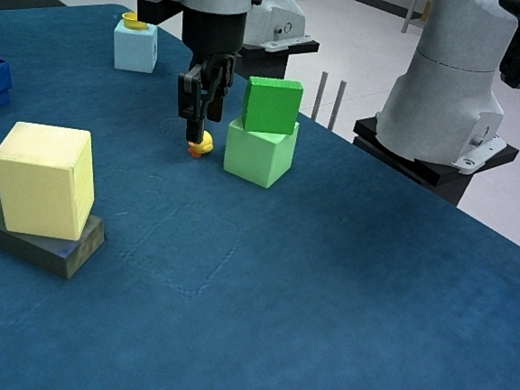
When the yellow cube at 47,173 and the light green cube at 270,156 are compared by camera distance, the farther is the light green cube.
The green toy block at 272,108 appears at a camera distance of 552 millimeters.
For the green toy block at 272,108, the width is 69 millimeters.
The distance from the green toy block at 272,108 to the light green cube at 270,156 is 59 millimeters.
